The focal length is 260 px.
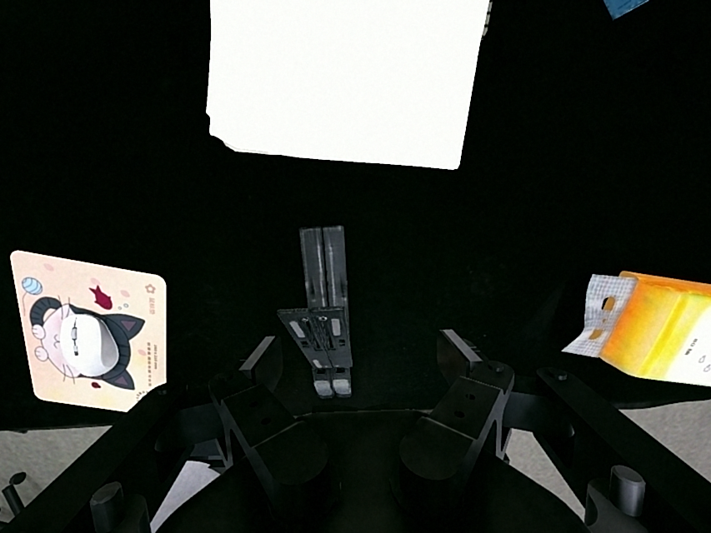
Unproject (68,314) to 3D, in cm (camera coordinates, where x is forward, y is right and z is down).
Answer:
(39.0, -42.6, 7.0)

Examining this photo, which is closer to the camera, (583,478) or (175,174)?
(583,478)

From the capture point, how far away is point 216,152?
13.05 inches

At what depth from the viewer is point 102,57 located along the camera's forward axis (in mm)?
299

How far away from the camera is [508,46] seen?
30.5 cm

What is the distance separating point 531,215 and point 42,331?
736mm

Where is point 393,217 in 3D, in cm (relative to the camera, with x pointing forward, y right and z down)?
(36.0, 5.2, -6.7)

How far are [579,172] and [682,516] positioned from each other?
418mm

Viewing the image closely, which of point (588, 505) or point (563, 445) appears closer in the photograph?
point (588, 505)

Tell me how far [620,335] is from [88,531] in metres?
0.529

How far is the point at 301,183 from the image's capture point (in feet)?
1.130

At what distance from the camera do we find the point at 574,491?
0.075 metres

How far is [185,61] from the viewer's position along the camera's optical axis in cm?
30.2

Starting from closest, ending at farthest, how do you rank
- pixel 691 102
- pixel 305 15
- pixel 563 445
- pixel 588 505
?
pixel 588 505
pixel 563 445
pixel 305 15
pixel 691 102

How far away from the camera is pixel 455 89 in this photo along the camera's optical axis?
1.015ft

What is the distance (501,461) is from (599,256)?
1.501 feet

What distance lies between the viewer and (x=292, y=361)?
0.425 meters

